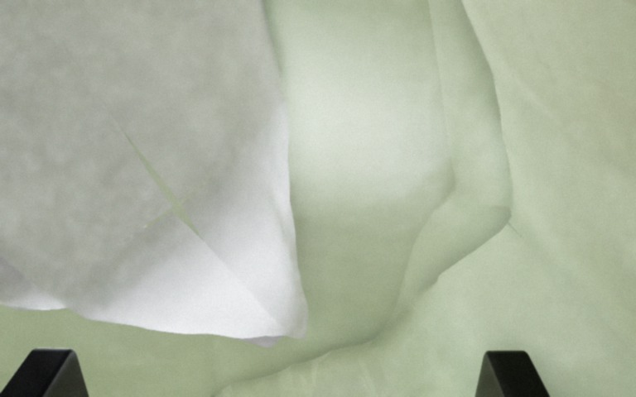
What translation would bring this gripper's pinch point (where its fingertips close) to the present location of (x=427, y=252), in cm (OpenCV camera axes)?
(3.5, -1.8, 2.6)

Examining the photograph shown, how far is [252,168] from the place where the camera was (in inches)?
3.42

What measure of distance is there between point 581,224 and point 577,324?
2.1 centimetres

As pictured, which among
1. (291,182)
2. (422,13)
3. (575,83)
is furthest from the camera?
(291,182)

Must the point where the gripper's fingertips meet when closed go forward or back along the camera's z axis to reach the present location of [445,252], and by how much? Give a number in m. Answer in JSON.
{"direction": "forward", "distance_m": 0.024}

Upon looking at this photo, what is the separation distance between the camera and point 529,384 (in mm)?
79

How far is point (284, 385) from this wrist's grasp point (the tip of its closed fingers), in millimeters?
64

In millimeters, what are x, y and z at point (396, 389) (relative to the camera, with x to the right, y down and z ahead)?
(21, 51, 132)

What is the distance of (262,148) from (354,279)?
61 millimetres

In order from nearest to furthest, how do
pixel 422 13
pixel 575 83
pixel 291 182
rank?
pixel 575 83 < pixel 422 13 < pixel 291 182

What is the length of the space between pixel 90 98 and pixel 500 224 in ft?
0.293

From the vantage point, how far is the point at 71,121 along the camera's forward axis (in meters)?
0.070

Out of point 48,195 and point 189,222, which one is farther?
point 189,222

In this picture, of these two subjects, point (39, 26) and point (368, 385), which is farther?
point (368, 385)

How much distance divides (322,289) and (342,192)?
0.034 m

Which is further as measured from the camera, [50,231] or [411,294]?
[411,294]

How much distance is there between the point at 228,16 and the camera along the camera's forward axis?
8.8cm

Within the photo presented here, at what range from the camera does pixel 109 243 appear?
0.073 m

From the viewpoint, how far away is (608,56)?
0.176 feet

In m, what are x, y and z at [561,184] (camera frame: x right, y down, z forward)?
(0.040, -0.002, 0.081)

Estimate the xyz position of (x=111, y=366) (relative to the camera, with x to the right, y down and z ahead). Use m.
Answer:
(-0.066, 0.054, 0.158)

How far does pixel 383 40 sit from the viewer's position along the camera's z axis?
102 mm

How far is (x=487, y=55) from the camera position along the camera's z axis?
9.1 centimetres

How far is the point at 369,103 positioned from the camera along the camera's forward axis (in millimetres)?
110

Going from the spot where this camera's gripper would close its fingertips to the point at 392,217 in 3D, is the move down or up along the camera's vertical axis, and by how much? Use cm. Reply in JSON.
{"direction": "up", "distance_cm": 2.7}

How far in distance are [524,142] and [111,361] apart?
0.452 feet
